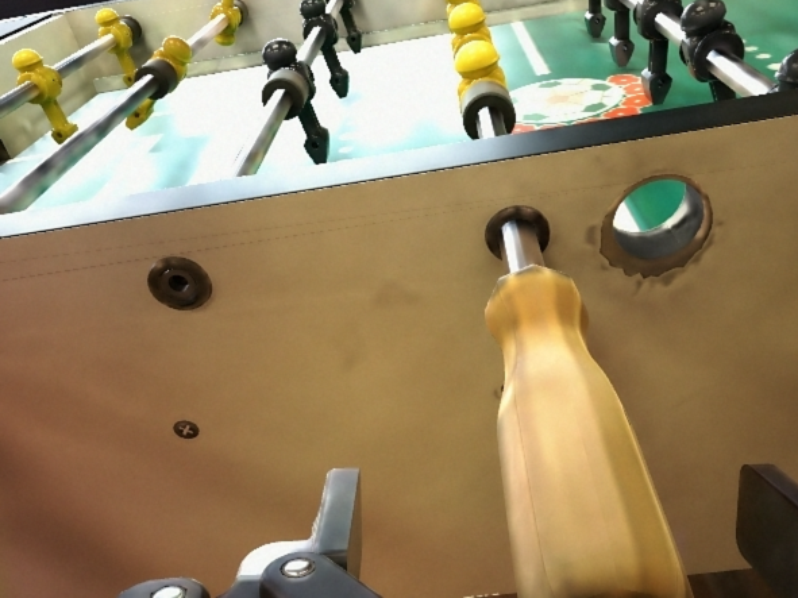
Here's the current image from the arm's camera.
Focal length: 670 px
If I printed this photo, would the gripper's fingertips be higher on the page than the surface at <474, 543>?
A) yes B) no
A
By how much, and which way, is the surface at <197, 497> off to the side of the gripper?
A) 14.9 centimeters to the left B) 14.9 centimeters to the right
A
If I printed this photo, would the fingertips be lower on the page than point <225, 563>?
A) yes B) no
B
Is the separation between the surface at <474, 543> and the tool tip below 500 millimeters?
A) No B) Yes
B
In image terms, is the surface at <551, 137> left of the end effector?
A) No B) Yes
A
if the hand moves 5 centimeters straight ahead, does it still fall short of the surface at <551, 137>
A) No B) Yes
B
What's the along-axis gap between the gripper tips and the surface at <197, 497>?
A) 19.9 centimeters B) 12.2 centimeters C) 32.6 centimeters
A
